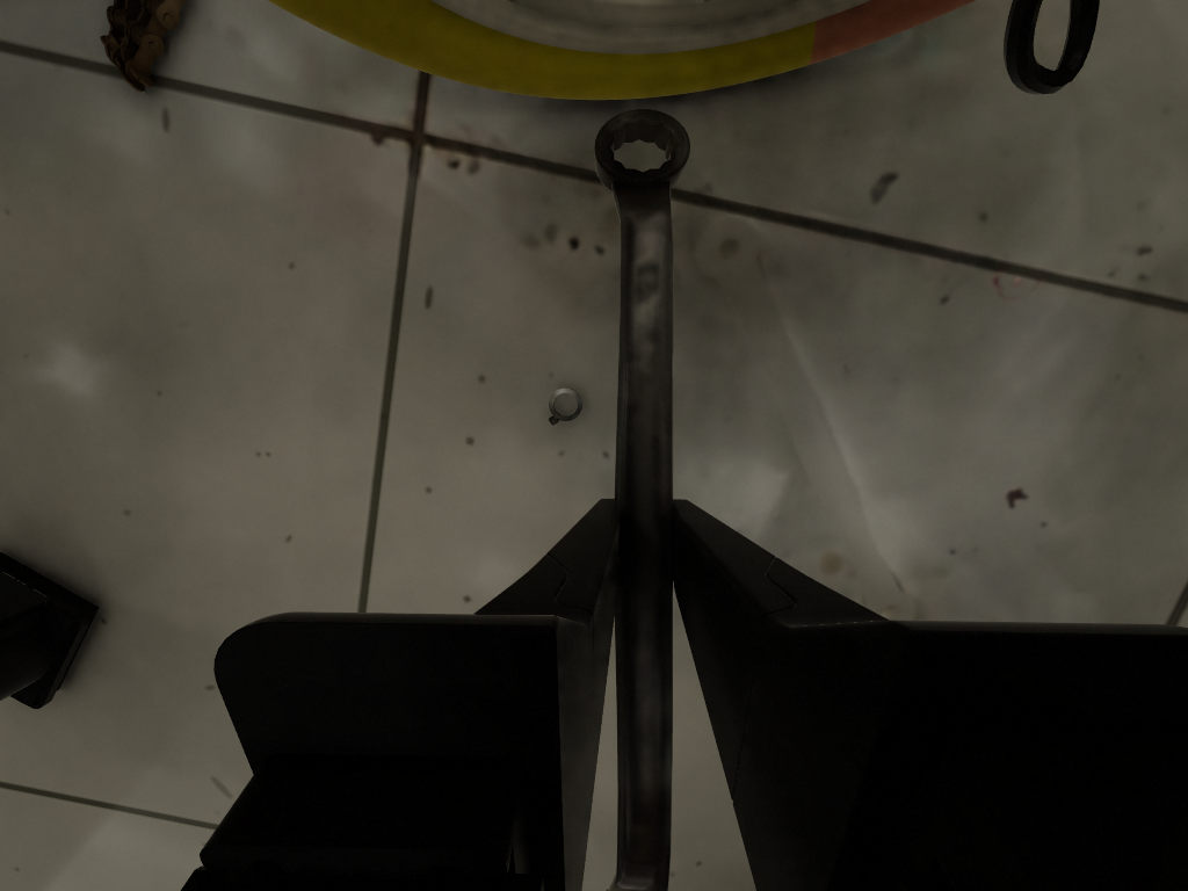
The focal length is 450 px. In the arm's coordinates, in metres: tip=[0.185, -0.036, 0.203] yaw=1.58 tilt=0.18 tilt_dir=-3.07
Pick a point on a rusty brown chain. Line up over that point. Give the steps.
Rusty brown chain: at (127, 21)
Spot straight below the gripper: (622, 441)
Error right in the picture ~ -0.201 m
Error up in the picture ~ 0.169 m
Picture right, in the arm's axes = (cos(yaw), sin(yaw)) = (cos(1.58), sin(1.58)) = (-0.009, 1.000)
Picture up, in the arm's axes = (-sin(yaw), cos(yaw)) = (-1.000, -0.009)
Move = error right * picture right + error up * picture up = -0.201 * (-0.009, 1.000) + 0.169 * (-1.000, -0.009) = (-0.167, -0.203) m
Goal = tip + move = (0.185, -0.036) + (-0.167, -0.203) = (0.018, -0.239) m
Length of the move = sqrt((-0.167)**2 + (-0.203)**2) = 0.263 m
Lined up to begin with (within 0.02 m)? 0.263 >= 0.02, so no
